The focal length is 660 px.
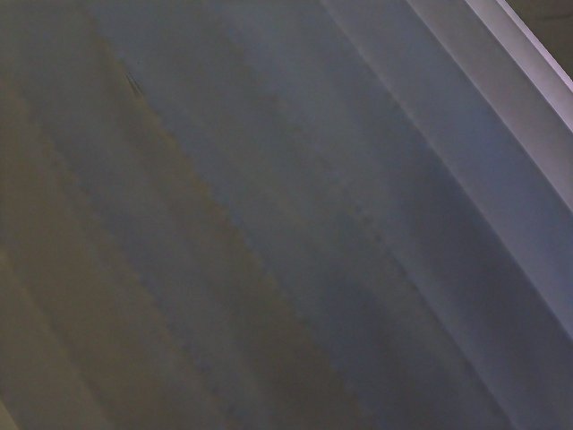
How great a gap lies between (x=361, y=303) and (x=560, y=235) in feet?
0.132

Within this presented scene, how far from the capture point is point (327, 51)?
11.9 centimetres

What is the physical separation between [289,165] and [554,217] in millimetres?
49

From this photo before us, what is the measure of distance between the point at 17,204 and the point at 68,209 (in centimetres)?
1.1

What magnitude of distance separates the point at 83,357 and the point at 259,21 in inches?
2.62

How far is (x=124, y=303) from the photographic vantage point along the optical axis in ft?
0.359

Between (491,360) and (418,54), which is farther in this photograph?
(418,54)

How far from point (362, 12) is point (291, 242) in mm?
49

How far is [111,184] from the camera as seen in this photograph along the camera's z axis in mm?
112

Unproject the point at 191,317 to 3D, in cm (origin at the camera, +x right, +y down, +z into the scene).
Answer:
(-1.6, 1.7, 10.7)

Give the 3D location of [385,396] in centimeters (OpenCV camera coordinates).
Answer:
(1.5, 2.8, 10.2)

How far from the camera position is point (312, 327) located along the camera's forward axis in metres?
0.104

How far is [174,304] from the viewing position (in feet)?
0.352

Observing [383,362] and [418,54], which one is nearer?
[383,362]

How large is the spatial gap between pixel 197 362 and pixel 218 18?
0.197ft

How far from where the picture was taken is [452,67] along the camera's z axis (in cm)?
12.6

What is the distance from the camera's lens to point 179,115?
11.3 cm

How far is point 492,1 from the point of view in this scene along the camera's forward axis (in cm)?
15.4

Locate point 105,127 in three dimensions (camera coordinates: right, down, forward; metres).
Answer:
(-0.032, -0.015, 0.114)

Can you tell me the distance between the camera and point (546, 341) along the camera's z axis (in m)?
0.108
